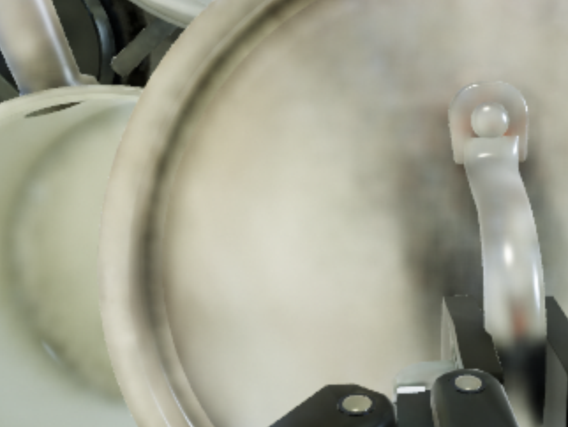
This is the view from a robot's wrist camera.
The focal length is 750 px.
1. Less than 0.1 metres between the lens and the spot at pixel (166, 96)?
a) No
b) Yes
a
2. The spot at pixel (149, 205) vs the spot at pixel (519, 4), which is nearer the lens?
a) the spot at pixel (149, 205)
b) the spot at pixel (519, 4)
b
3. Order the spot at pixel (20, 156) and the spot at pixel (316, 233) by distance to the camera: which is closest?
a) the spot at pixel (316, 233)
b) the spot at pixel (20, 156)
a
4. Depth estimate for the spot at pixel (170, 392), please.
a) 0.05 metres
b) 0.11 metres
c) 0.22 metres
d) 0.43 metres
c
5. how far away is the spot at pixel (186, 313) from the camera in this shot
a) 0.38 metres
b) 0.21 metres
b
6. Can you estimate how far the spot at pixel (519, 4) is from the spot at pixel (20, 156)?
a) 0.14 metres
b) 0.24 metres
b
